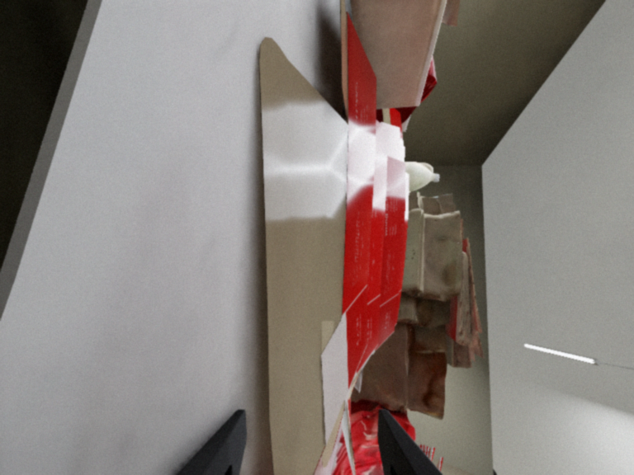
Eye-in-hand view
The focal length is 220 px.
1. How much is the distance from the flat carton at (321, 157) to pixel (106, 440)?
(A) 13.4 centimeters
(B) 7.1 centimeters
A
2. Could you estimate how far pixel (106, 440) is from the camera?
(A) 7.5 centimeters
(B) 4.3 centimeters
B
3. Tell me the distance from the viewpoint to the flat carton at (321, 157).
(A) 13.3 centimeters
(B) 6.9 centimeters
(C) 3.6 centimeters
A
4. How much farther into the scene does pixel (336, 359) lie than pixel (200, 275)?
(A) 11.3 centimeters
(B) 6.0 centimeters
A
